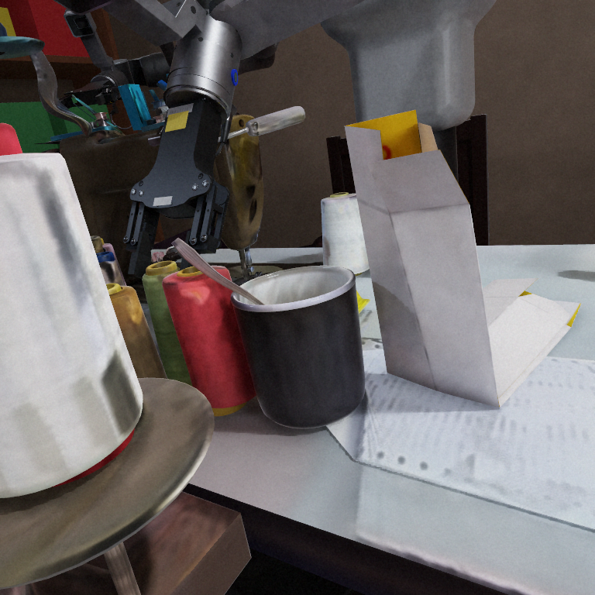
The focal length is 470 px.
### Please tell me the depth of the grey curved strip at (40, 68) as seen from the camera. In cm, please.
Roughly 65.4 cm.

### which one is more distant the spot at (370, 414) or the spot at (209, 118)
The farther one is the spot at (209, 118).

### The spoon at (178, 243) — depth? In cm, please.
30.2 cm or so.

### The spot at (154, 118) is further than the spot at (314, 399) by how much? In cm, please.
It's 31.7 cm farther away.

